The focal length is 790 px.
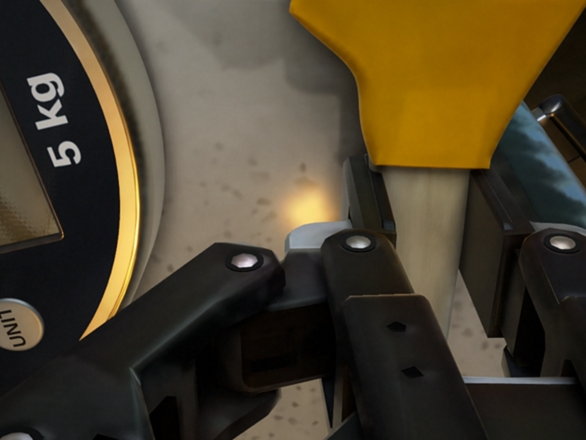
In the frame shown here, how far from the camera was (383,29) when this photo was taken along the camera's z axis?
0.14m

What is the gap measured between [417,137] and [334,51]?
0.02m

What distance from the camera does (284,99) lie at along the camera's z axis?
0.593 feet

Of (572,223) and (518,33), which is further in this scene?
(572,223)

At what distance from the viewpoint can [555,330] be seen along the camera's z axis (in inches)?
4.33

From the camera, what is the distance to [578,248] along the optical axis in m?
0.13

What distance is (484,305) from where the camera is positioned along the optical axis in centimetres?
14.8

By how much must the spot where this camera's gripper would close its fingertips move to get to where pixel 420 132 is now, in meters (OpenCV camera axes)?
(-0.001, -0.012, -0.022)

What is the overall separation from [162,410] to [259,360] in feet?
0.07

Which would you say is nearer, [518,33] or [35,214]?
[518,33]

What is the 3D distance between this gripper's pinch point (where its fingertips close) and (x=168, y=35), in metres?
0.06

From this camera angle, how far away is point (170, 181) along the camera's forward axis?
0.626 ft

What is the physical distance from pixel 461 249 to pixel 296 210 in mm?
45

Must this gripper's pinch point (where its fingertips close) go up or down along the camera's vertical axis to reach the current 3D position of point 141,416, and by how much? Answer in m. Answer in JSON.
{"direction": "down", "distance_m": 0.027}

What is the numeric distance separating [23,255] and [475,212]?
0.323ft

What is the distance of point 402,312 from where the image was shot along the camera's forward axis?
0.10m

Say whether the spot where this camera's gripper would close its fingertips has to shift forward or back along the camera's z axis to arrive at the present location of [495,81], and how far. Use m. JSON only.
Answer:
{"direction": "back", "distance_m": 0.024}

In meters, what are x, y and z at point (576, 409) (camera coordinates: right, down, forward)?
(0.034, 0.023, 0.098)

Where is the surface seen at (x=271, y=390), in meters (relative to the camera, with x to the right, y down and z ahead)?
(-0.004, 0.028, 0.129)

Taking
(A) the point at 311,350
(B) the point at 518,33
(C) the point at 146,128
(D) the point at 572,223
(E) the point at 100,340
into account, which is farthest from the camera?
(D) the point at 572,223

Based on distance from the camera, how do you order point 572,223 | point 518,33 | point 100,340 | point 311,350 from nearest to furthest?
point 100,340 → point 311,350 → point 518,33 → point 572,223

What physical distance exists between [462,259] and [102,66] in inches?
3.27

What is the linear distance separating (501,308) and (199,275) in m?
0.06

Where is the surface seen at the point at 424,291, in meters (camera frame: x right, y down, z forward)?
(0.027, 0.015, 0.166)

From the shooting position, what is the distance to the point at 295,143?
186 mm

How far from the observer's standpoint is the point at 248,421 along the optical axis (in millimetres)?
126
